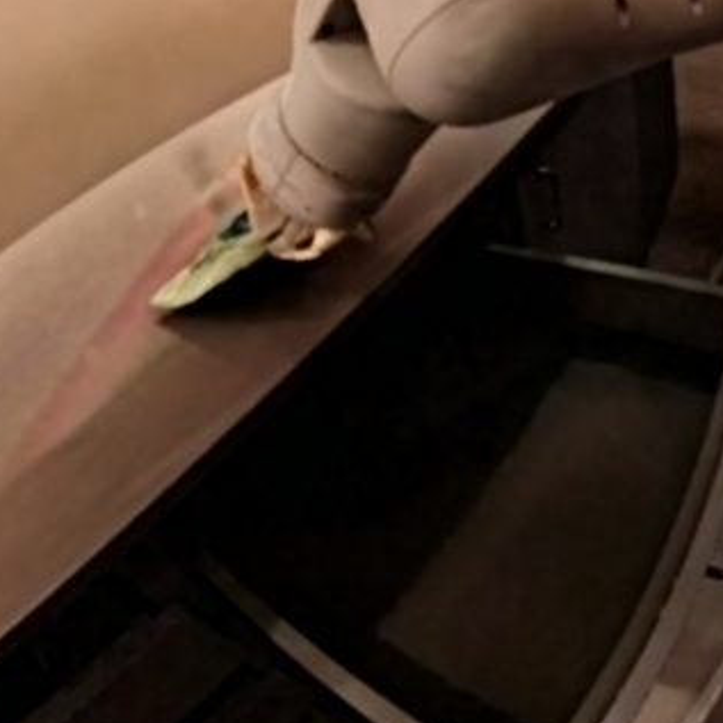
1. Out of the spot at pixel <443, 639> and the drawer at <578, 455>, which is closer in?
the spot at pixel <443, 639>
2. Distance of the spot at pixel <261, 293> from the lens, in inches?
18.6 inches
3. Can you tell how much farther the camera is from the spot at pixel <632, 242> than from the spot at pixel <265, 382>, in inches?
33.0 inches
